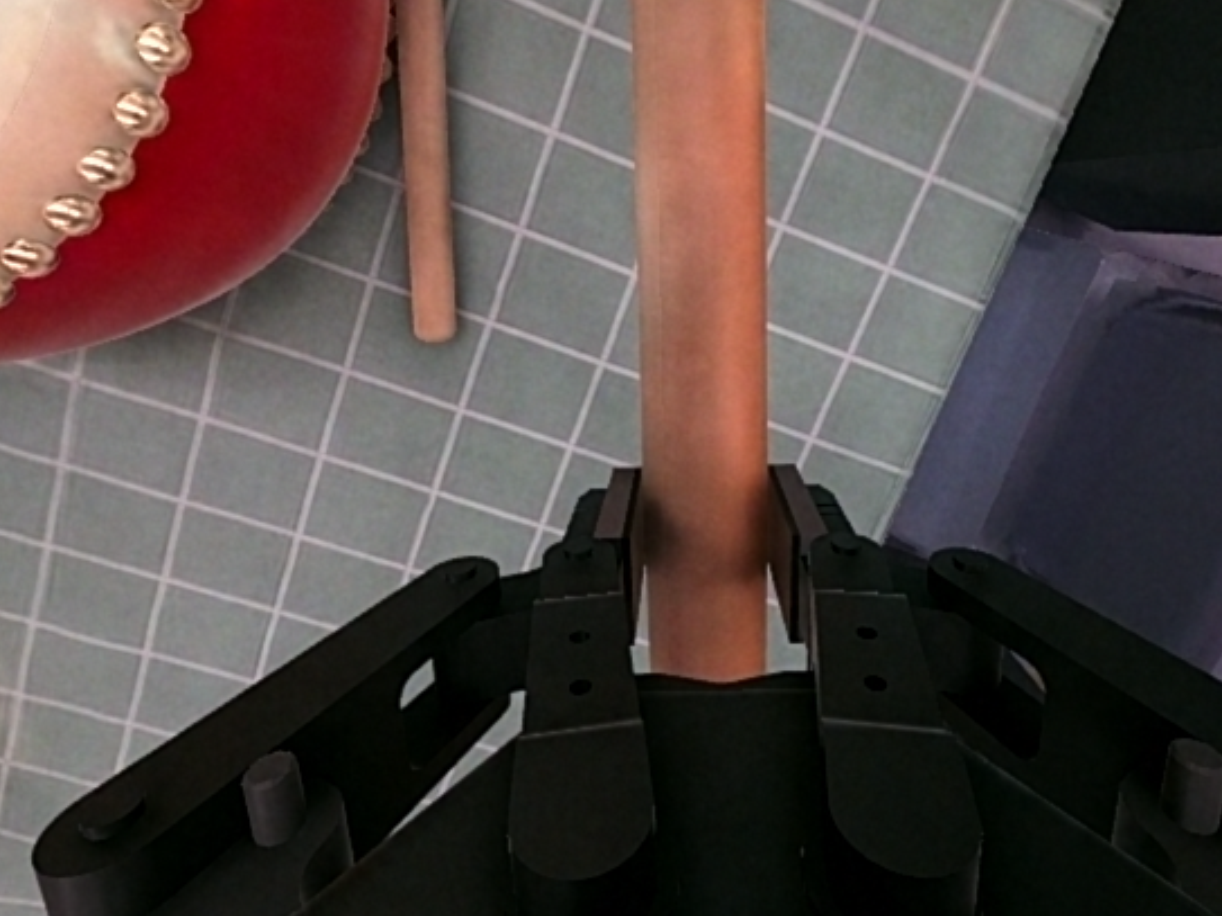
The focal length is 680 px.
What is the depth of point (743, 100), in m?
0.122
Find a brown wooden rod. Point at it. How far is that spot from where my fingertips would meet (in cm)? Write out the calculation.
Where the fingertips would meet: pixel (706, 521), depth ≈ 15.2 cm
Brown wooden rod: pixel (719, 214), depth ≈ 12.4 cm
Ahead = object depth − fingertip depth = 12.4 − 15.2 = -2.8 cm
Right of the fingertips ≈ 0.1 cm
Down from the fingertips ≈ -6.1 cm
Distance = √(ahead² + right² + down²) = √((-2.8)² + 0.1² + (-6.1)²) = 6.7 cm
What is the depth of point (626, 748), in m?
0.062
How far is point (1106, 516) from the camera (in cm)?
39.3
